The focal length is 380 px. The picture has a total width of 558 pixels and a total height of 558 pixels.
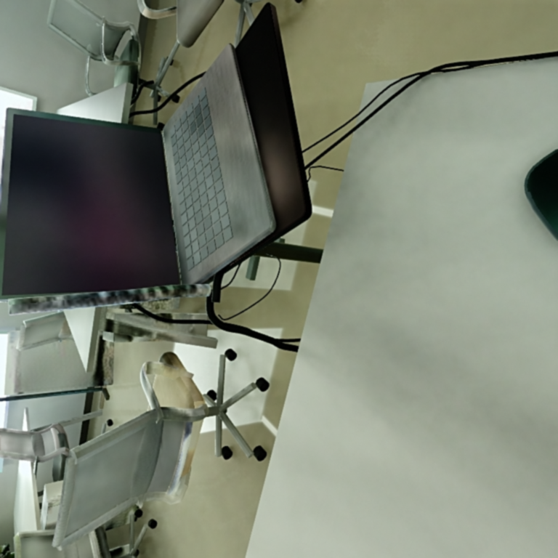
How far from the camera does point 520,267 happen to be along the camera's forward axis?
365mm

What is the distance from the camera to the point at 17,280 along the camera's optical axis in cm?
47.8

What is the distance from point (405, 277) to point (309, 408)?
25.6 centimetres

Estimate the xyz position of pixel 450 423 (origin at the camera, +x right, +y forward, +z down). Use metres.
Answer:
(0.184, 0.409, 0.155)

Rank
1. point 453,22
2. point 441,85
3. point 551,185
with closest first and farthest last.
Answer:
point 551,185, point 441,85, point 453,22

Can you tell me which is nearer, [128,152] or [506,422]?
[506,422]

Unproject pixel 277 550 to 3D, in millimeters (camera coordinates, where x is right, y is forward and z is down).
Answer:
(-2, 620, 441)

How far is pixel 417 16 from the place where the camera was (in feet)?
4.374

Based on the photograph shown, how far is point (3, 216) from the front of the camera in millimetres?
504

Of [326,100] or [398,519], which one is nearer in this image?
[398,519]

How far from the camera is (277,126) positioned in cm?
45.8

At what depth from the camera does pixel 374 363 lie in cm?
49.3

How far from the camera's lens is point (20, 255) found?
49.2cm

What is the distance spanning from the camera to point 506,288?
374 mm

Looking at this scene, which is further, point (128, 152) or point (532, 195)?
point (128, 152)

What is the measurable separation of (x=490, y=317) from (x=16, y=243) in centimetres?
57.2

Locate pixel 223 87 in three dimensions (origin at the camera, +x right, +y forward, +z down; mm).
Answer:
(-79, 546, -274)

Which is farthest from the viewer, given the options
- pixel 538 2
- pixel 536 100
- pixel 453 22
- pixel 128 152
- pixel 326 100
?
pixel 326 100

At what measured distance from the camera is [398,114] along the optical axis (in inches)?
19.23

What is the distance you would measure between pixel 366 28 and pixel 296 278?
1057mm

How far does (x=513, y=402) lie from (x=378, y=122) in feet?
1.221

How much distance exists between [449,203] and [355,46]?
56.26 inches

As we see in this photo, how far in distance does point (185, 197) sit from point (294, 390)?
0.347m
